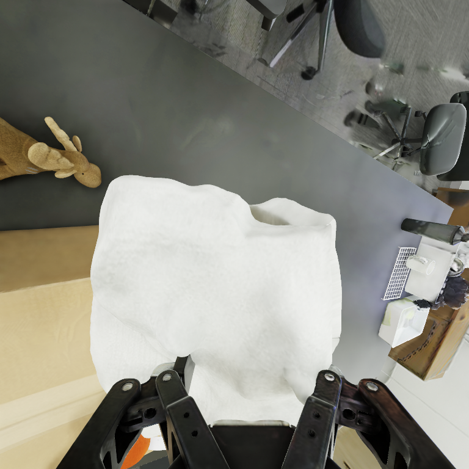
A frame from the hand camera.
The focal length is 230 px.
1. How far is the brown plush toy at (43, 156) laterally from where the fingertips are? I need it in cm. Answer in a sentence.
The left/right gap between the gripper fingers and the brown plush toy measures 31.2 cm to the left.
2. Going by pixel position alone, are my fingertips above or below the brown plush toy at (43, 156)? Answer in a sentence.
The fingertips appear below the brown plush toy at (43, 156) in the image.
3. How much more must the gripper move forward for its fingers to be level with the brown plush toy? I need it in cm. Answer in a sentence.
The remaining forward travel before the fingers are even with the brown plush toy is 22.4 cm.
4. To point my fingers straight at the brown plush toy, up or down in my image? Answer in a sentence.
The gripper, to aim squarely at the brown plush toy, must move in the image up.
